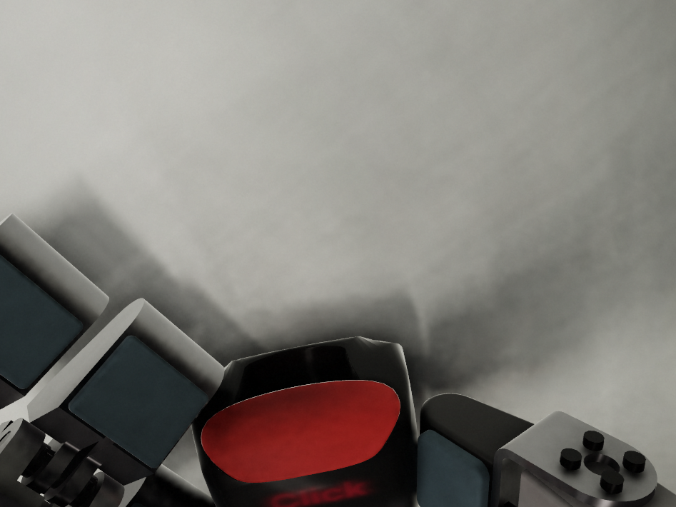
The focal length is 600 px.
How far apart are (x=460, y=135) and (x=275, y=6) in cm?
4.7

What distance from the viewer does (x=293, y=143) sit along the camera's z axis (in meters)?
0.13

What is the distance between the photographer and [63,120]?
0.404 feet

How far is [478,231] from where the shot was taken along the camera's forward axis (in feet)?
0.47

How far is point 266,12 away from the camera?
0.12 meters

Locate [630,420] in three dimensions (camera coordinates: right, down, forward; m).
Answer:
(0.088, 0.050, 0.177)

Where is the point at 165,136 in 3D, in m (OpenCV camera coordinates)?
(-0.036, -0.025, 0.126)

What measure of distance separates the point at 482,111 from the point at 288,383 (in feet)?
0.26

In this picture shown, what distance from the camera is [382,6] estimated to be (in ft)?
0.38

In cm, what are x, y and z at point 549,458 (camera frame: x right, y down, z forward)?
(4.0, 3.9, 11.3)

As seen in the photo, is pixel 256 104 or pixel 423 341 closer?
pixel 256 104

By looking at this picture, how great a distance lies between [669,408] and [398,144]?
0.393 feet

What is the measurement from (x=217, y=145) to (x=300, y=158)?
1.8 cm

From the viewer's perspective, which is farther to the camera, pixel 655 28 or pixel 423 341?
pixel 423 341

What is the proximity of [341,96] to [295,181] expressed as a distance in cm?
2.1

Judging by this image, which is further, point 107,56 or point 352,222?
point 352,222

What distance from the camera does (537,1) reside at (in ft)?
0.39

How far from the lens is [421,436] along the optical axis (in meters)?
0.13

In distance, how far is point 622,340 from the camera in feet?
0.53

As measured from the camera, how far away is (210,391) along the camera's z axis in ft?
0.43
